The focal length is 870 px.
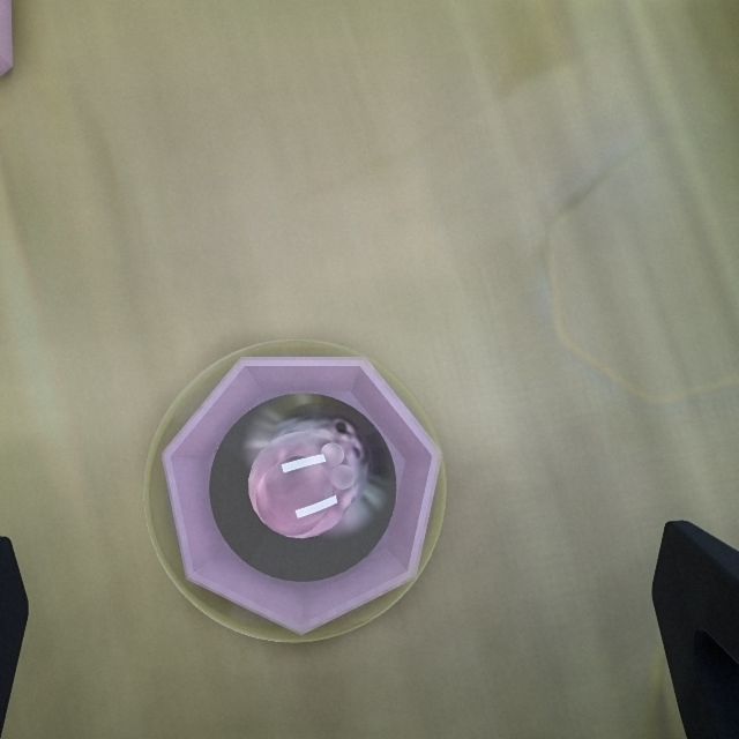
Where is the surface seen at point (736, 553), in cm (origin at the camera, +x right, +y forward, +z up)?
(4.4, 10.5, -2.2)

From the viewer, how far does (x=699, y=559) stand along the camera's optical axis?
4.21 inches

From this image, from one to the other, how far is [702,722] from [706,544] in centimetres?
2.2

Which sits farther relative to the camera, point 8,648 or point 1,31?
point 1,31

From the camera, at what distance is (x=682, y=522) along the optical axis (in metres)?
0.12

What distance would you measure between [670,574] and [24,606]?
0.09 m

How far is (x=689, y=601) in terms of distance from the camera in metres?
0.11

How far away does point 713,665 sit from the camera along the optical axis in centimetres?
10.9

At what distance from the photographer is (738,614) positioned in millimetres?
97

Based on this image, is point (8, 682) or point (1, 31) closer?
point (8, 682)

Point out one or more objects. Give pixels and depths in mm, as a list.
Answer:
- pink snow globe (338,530): 107 mm

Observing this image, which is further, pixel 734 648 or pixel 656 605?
pixel 656 605

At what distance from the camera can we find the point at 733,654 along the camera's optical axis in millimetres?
99

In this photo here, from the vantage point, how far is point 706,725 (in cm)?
10.7

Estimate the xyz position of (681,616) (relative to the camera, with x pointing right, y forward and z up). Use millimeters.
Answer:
(41, 113, -32)

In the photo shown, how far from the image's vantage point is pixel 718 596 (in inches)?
4.00
